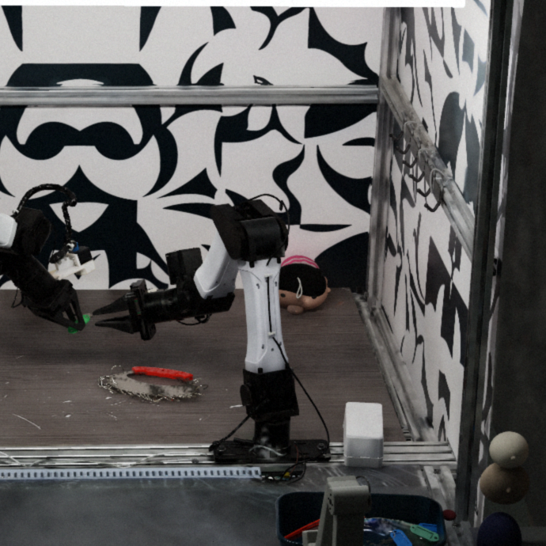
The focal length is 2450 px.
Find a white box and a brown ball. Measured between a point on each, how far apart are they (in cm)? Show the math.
White box: at (356, 420), depth ≈ 424.7 cm
Brown ball: at (506, 490), depth ≈ 390.5 cm
Offset in the image plane ≈ 24.3 cm
Depth offset = 424.7 − 390.5 = 34.2 cm
Straight-line distance = √(offset in the image plane² + depth offset²) = √(24.3² + 34.2²) = 42.0 cm
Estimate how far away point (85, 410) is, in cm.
438.2
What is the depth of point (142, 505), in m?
4.046
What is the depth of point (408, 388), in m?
4.618
